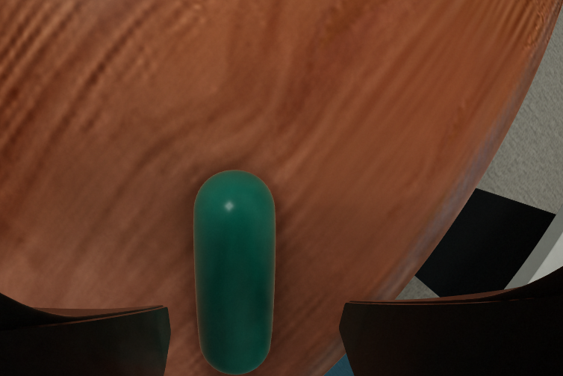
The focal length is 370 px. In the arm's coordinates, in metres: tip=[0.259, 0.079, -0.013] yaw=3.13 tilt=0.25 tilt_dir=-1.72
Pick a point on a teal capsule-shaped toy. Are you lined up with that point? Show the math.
Teal capsule-shaped toy: at (223, 249)
Spot straight below the gripper: (255, 313)
Gap right in the image ≈ -0.009 m
Gap up in the image ≈ 0.022 m
Image right, in the arm's axes = (cos(yaw), sin(yaw)) = (cos(3.13), sin(3.13)) = (-1.000, 0.012)
Image up, in the arm's axes = (-sin(yaw), cos(yaw)) = (-0.012, -1.000)
Move = gap right * image right + gap up * image up = -0.009 * (-1.000, 0.012) + 0.022 * (-0.012, -1.000) = (0.009, -0.022) m
Goal = tip + move = (0.259, 0.079) + (0.009, -0.022) = (0.268, 0.057) m
Length of the move = sqrt(0.009^2 + (-0.022)^2) = 0.024 m
Lined up (within 0.02 m)? 0.024 >= 0.02, so no
